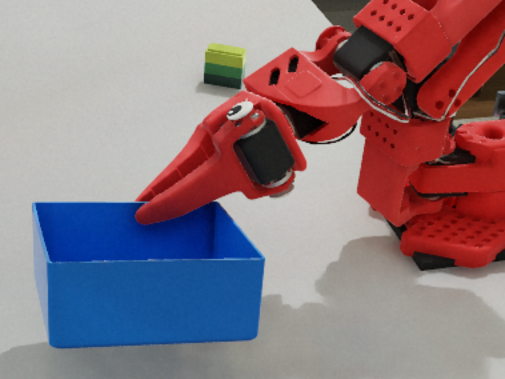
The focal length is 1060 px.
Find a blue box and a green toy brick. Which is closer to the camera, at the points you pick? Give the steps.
Blue box: pixel (188, 279), depth: about 52.5 cm
Green toy brick: pixel (229, 60), depth: about 87.0 cm
Compare the depths: 52.5 < 87.0
Closer: blue box
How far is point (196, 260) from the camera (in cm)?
52.2
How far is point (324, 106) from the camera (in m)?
0.606
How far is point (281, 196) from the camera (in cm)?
61.2
